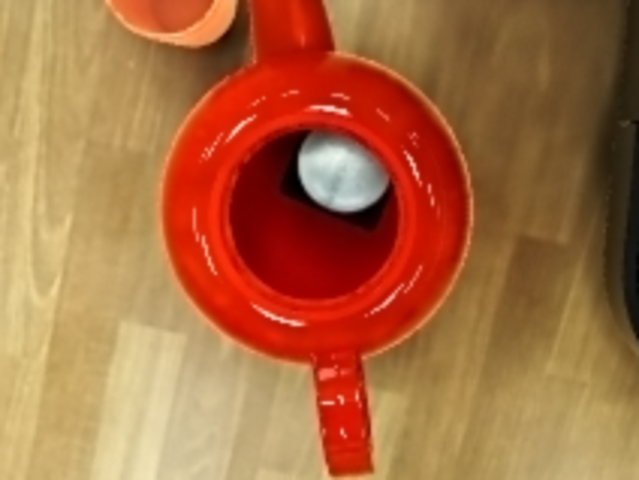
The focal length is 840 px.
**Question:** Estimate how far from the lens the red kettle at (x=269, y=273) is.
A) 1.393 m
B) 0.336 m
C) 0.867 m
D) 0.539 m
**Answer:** B

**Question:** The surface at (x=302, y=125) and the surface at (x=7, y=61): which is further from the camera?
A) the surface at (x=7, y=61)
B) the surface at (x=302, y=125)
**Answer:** A

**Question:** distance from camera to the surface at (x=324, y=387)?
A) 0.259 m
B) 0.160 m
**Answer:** A

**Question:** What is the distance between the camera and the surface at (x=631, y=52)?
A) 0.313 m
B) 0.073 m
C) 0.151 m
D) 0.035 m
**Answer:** A

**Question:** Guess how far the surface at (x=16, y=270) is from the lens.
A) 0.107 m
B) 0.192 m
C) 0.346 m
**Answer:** C

